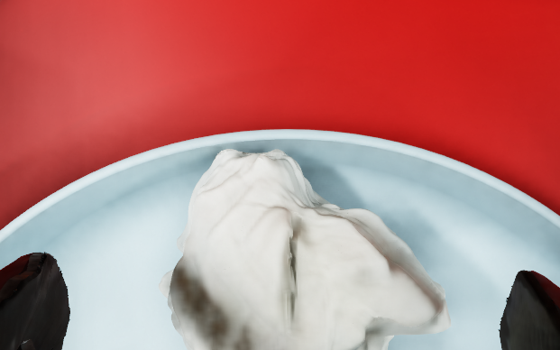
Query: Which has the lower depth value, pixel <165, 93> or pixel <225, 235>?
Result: Going with pixel <225, 235>.
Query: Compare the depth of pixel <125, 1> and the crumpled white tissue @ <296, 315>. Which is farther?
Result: The more distant is pixel <125, 1>.
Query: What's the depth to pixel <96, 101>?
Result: The camera is 142mm from pixel <96, 101>.
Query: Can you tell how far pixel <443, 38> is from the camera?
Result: Around 140mm.
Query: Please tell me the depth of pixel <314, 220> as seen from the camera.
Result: It's 114mm away.
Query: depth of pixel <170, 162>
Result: 126mm from the camera.
